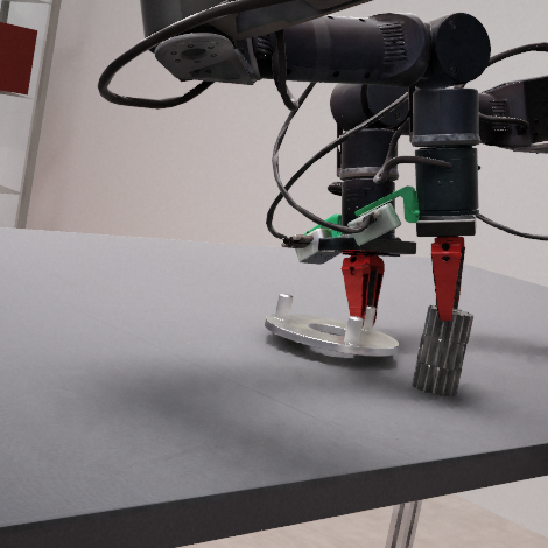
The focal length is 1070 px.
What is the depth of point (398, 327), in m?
1.306
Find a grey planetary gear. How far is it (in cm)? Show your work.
Location: (434, 384)
Opposite edges: (413, 375), (458, 383)
Size in pixels = √((458 − 413)² + (383 − 375)²) = 46 px
Real size ≈ 4.1 cm
Distance from the camera = focal length × real size / size in pixels = 1070 × 4.1 / 46 = 95.4 cm
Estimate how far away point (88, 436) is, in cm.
68.2
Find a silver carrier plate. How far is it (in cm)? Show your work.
Location: (374, 344)
Opposite edges: (265, 316), (382, 333)
Size in pixels = √((382 − 265)² + (333 − 316)²) = 118 px
Real size ≈ 12.7 cm
Distance from the camera = focal length × real size / size in pixels = 1070 × 12.7 / 118 = 115.2 cm
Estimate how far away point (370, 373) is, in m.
1.020
